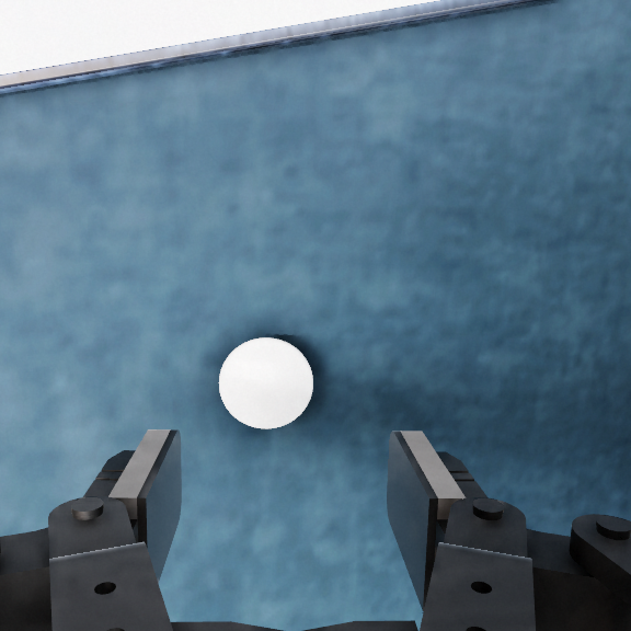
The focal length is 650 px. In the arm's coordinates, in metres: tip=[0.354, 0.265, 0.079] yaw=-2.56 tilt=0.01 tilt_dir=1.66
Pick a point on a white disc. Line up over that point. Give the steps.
White disc: at (260, 393)
Where the gripper would land: (283, 407)
Offset right in the picture ≈ -0.007 m
Offset up in the picture ≈ 0.004 m
Picture right, in the arm's axes = (cos(yaw), sin(yaw)) = (cos(-2.56), sin(-2.56)) = (-0.836, -0.549)
Picture up, in the arm's axes = (-sin(yaw), cos(yaw)) = (0.549, -0.836)
Move = offset right · picture right + offset up · picture up = -0.007 · (-0.836, -0.549) + 0.004 · (0.549, -0.836) = (0.008, 0.000) m
Goal = tip + move = (0.354, 0.265) + (0.008, 0.000) = (0.362, 0.265) m
Length of the move = √(0.008² + 0.000²) = 0.008 m
Already lined up (within 0.02 m)? 0.008 < 0.02, so yes
